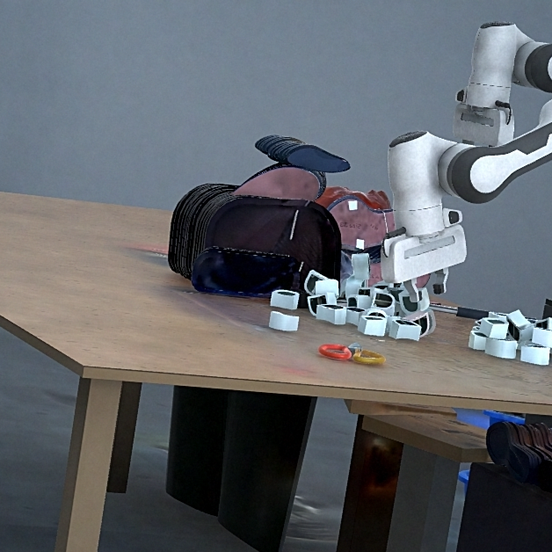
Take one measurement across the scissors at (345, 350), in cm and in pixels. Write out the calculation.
Real span ≈ 10.4 cm
Opposite edges: (320, 346), (383, 356)
Apparent span = √((383 − 320)² + (356 − 346)²) = 64 px
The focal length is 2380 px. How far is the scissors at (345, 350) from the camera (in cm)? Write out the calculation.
Distance = focal length × real span ÷ apparent span = 2380 × 10.4 ÷ 64 = 386.8 cm
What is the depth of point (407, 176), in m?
4.228
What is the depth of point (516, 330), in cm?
425.9
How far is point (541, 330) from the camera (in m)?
4.206
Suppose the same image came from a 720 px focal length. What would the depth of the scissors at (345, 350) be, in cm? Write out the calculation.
Distance = focal length × real span ÷ apparent span = 720 × 10.4 ÷ 64 = 117.0 cm
